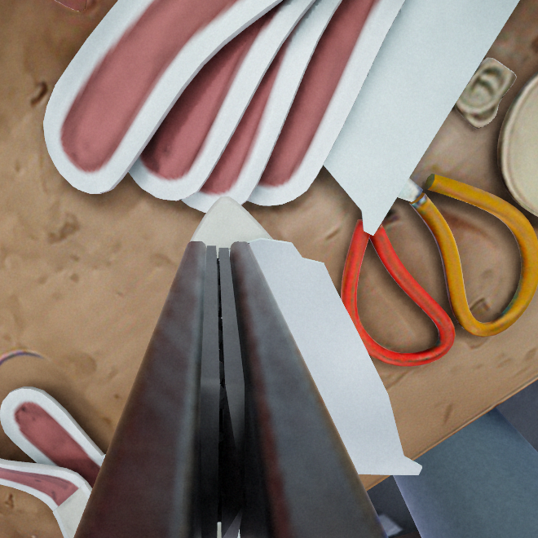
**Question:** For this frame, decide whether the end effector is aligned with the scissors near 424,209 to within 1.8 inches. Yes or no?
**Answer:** No.

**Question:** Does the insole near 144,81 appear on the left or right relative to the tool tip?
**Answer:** left

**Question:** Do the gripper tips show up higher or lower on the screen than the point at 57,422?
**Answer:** Higher.

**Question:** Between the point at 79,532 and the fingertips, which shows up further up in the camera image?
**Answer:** The fingertips.

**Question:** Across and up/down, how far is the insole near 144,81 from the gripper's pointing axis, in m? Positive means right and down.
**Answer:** [-0.033, -0.051]

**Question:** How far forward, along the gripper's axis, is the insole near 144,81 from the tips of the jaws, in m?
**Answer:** 0.137

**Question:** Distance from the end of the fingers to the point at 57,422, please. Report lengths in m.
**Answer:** 0.250

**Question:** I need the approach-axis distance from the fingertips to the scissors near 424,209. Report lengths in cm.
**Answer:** 14.8

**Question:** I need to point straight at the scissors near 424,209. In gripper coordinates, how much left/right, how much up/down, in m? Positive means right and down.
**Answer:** [0.116, 0.011]

